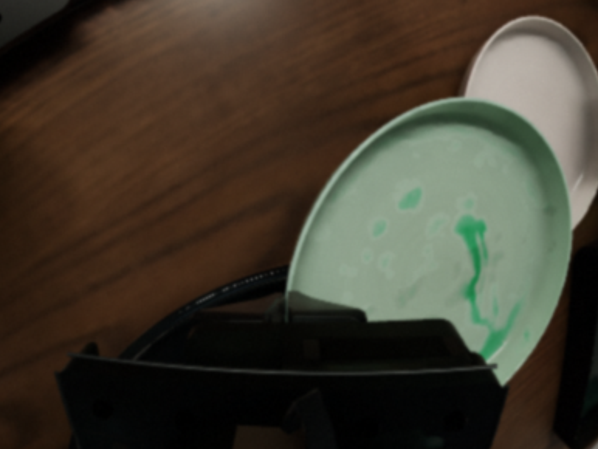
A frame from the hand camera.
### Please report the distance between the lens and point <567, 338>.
About 398 millimeters from the camera.

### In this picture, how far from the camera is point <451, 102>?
About 185 millimeters.

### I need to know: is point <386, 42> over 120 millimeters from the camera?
Yes

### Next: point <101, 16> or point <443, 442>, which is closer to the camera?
Point <443, 442>, it seems.

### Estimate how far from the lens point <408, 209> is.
It's about 211 millimeters away.

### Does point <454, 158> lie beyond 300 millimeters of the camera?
No

